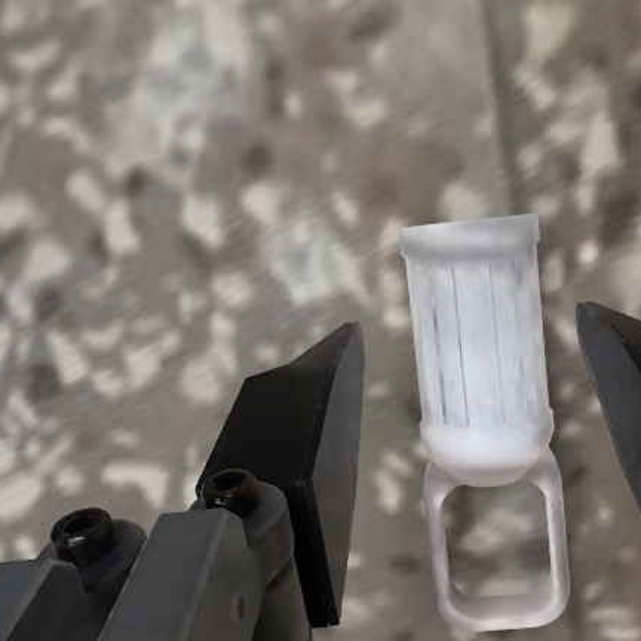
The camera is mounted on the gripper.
If the hand keeps moving straight where it points, how far until the fingertips are level with point (530, 215)? about 0.5 inches
Alignment to point (417, 267), two components please: lateral and vertical. 0.4 inches left, then 0.3 inches up
which direction should the robot hand go, and how much, to face point (530, 215) straight on 0.5 inches right, then 0.7 inches up
Say the move that gets the fingers lined up with point (423, 309). 0.3 inches left, then 0.1 inches up
How far must I push the gripper forward so the fingertips line up with point (417, 267)? about 0.4 inches
How far forward of the tool tip is point (423, 309), along the tool axis? about 0.2 inches
